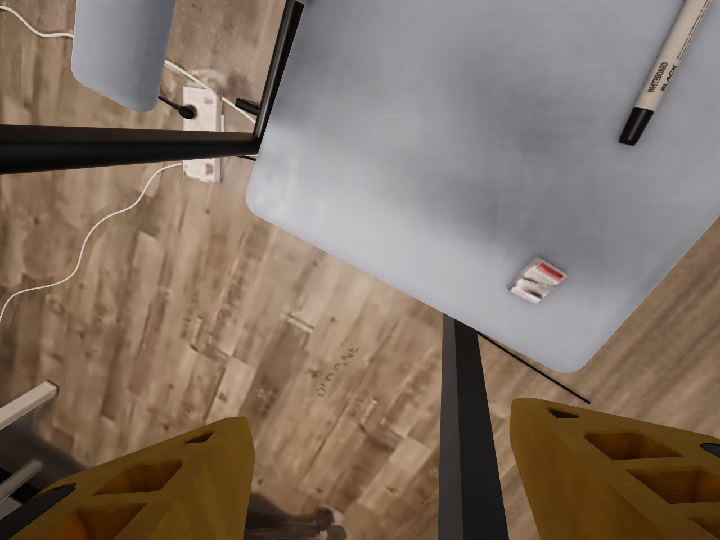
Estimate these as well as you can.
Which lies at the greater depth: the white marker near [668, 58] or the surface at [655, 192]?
surface at [655, 192]
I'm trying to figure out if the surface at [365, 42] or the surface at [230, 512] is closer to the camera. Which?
surface at [230, 512]
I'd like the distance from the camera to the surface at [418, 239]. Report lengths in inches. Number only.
16.3
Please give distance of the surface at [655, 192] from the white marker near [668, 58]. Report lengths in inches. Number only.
4.5
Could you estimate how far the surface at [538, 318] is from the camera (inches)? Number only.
16.3
